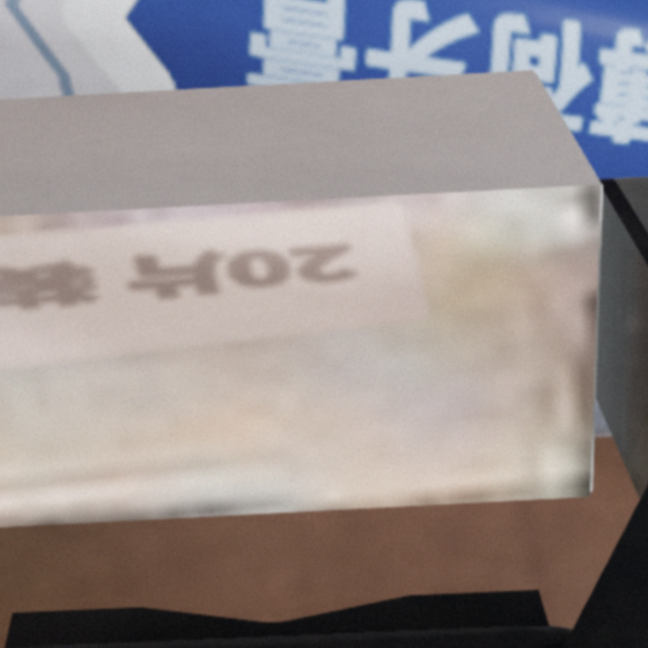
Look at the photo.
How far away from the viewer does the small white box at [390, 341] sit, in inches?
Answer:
It's roughly 6 inches from the lens.
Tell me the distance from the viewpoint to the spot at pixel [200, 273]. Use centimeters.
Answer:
14 centimeters.
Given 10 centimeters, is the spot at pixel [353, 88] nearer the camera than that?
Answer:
No
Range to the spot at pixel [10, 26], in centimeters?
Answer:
Roughly 22 centimeters.
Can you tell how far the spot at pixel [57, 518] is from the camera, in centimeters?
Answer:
It's roughly 15 centimeters from the lens.
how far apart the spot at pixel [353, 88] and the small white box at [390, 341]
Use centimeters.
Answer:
Roughly 3 centimeters.
